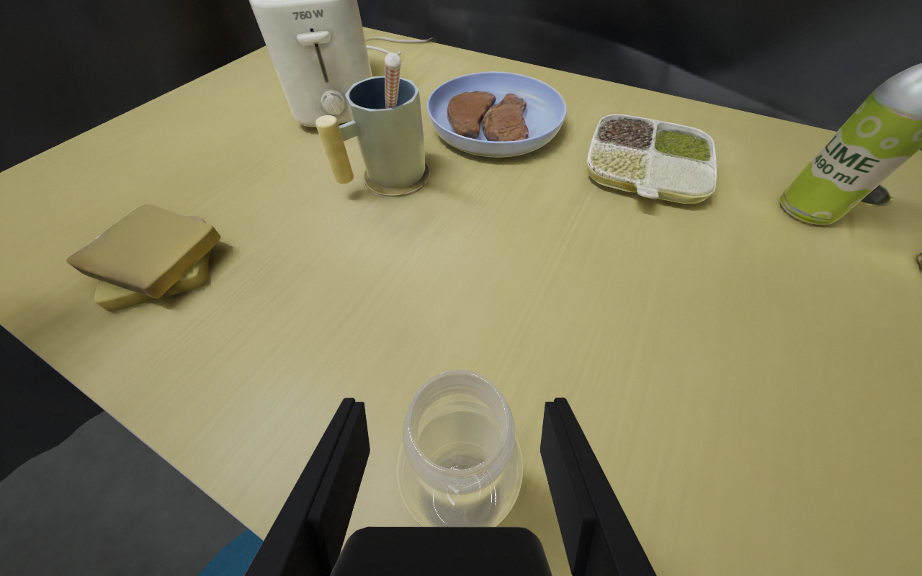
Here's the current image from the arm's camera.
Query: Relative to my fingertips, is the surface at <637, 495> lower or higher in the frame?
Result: The surface at <637, 495> is lower in the frame.
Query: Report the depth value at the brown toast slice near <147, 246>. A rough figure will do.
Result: ~37 centimeters.
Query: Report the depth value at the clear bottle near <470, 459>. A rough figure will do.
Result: ~25 centimeters.
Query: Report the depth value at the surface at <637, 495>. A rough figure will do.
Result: ~27 centimeters.
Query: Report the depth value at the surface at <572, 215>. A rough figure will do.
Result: ~45 centimeters.
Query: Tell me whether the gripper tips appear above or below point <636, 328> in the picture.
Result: In the picture, the gripper tips are below point <636, 328>.
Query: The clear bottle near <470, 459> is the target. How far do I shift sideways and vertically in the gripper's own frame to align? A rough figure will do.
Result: 1 centimeter right, then 11 centimeters down.
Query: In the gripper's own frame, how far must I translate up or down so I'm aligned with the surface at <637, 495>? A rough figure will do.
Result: The gripper should go 15 centimeters down.
